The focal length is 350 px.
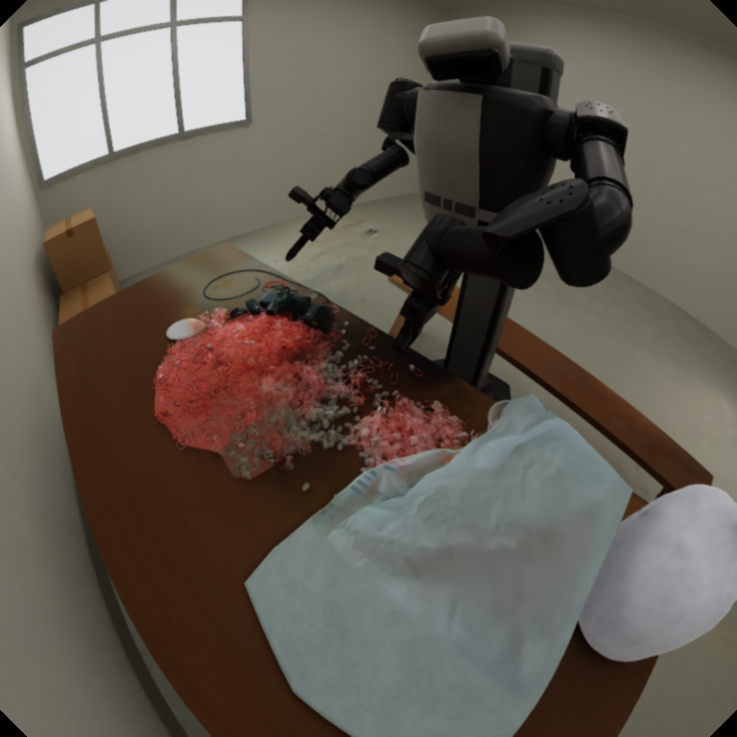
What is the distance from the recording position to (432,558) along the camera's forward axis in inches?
17.92

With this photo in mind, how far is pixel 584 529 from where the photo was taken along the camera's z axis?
14.95 inches

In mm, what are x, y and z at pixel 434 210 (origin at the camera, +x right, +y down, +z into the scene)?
(140, -336, 676)

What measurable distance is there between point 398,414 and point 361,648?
0.468 metres

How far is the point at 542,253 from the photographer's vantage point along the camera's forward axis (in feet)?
1.346

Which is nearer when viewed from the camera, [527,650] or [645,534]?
[527,650]

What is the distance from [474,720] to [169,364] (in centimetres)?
100.5

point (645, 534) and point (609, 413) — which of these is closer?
point (645, 534)

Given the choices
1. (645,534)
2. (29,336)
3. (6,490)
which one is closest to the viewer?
(645,534)

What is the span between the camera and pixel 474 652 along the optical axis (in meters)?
0.342

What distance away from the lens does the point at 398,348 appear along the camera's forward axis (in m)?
0.783

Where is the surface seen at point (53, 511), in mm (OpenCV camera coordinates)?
(-1176, 532, 830)

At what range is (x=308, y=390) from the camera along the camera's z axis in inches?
31.42

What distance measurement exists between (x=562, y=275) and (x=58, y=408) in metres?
2.135

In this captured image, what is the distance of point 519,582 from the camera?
0.383 meters

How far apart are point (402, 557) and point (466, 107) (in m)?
0.769

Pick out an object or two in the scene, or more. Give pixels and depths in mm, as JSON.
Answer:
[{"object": "pale blue sack", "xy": [471, 618], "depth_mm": 376}, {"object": "black charger", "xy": [324, 317], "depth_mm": 942}, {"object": "wooden bench", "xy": [684, 472], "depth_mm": 880}]

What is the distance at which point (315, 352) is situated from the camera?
889 mm
